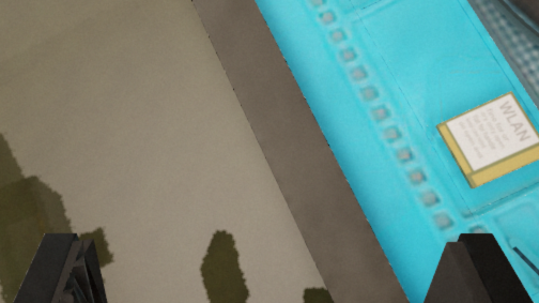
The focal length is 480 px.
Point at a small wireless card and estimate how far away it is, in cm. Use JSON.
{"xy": [479, 152], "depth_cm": 17.4}
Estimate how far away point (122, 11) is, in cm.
20.5
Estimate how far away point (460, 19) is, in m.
0.189
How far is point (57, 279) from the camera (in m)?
0.088
